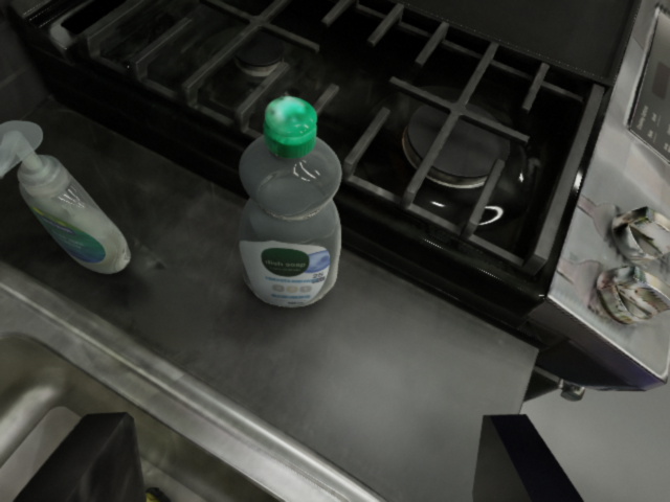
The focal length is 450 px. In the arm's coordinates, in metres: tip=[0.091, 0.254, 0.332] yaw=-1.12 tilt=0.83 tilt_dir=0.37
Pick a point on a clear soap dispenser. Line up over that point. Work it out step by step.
Clear soap dispenser: at (76, 238)
Where the gripper would land: (293, 488)
Error right in the image ≈ -0.190 m
Error up in the image ≈ 0.185 m
Image right, in the arm's axes = (cos(yaw), sin(yaw)) = (cos(-1.12), sin(-1.12)) = (0.436, -0.900)
Image up, in the arm's axes = (-sin(yaw), cos(yaw)) = (0.900, 0.436)
Move = error right × image right + error up × image up = -0.190 × (0.436, -0.900) + 0.185 × (0.900, 0.436) = (0.084, 0.252) m
New position = tip + move = (0.091, 0.254) + (0.084, 0.252) = (0.175, 0.506) m
Length of the move = √(0.084² + 0.252²) = 0.266 m
Lined up to begin with (within 0.02 m)? 0.266 ≥ 0.02, so no
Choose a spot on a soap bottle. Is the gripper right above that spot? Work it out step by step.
Soap bottle: at (280, 269)
Where the gripper would land: (293, 488)
Error right in the image ≈ -0.018 m
Error up in the image ≈ 0.155 m
Image right, in the arm's axes = (cos(yaw), sin(yaw)) = (cos(-1.12), sin(-1.12)) = (0.436, -0.900)
Image up, in the arm's axes = (-sin(yaw), cos(yaw)) = (0.900, 0.436)
Move = error right × image right + error up × image up = -0.018 × (0.436, -0.900) + 0.155 × (0.900, 0.436) = (0.132, 0.084) m
New position = tip + move = (0.091, 0.254) + (0.132, 0.084) = (0.223, 0.338) m
Length of the move = √(0.132² + 0.084²) = 0.156 m
Lined up (within 0.02 m)? 0.156 ≥ 0.02, so no
